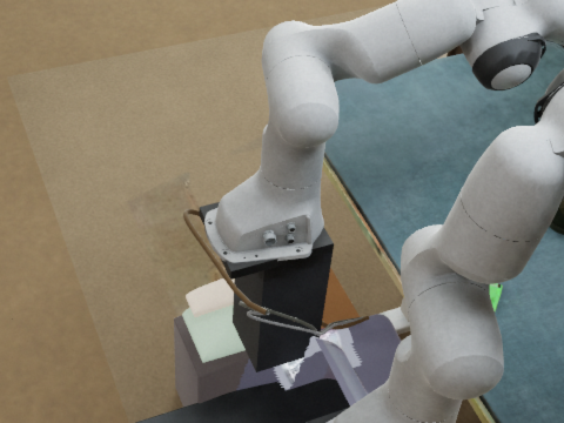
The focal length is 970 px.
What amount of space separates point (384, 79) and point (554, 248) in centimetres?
54.4

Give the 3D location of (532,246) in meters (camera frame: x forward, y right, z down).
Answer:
(1.126, 0.292, 0.040)

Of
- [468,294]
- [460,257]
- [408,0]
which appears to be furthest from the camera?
[408,0]

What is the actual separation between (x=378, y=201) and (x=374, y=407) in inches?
22.27

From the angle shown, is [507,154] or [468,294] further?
[468,294]

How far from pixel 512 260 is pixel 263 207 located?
26.07 inches

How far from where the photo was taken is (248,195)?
5.693 ft

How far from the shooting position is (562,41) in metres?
1.600

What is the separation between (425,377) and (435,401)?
4.97 inches

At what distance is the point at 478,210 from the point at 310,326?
847 millimetres

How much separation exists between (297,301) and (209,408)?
44.3 cm

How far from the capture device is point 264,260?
1.751 m

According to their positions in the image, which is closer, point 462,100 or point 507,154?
point 507,154

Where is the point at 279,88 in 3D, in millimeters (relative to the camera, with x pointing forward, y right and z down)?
(1522, -5, -193)

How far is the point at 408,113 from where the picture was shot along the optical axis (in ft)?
6.890

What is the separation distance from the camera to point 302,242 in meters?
1.778

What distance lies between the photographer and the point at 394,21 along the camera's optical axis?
1.501 metres

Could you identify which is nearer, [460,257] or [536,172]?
[536,172]

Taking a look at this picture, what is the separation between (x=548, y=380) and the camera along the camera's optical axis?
5.357 feet

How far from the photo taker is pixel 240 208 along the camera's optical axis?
1.734m

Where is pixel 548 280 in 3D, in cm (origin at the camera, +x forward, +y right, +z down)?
(179.0, 49.3, 12.7)

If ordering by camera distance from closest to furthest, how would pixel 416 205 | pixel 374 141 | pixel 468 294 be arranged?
pixel 468 294, pixel 416 205, pixel 374 141

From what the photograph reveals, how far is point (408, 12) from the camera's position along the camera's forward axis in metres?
1.498
